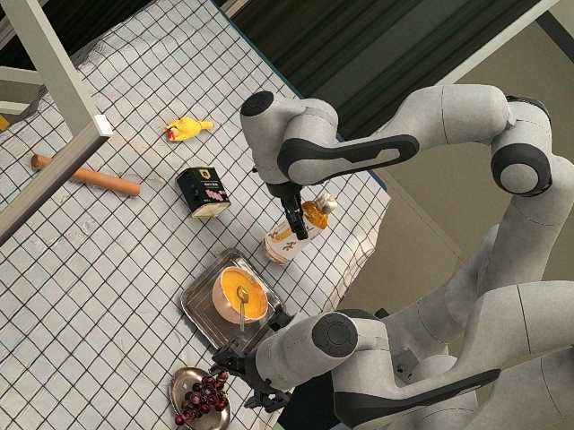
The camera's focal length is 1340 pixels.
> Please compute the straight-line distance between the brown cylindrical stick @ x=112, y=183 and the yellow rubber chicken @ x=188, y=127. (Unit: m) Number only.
0.31
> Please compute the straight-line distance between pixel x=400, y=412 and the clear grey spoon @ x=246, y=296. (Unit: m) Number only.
0.61
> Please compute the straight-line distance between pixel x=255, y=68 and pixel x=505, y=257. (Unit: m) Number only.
0.85
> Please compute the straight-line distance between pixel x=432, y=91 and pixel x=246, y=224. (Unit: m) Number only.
0.55
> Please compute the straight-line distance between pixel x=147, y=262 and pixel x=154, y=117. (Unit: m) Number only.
0.39
